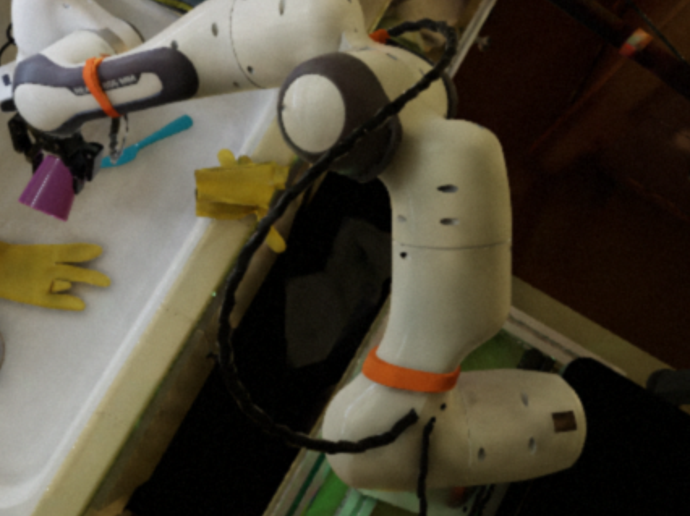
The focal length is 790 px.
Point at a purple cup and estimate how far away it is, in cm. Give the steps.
Location: (54, 199)
Opposite edges: (32, 176), (74, 195)
Size in pixels = sqrt((74 - 32)^2 + (195 - 176)^2) = 46 px
Physical size ≈ 6.6 cm
Distance = focal length * physical size / size in pixels = 790 * 6.6 / 46 = 113.3 cm
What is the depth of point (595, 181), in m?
2.146
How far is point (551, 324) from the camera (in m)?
1.206
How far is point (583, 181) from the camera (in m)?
2.143
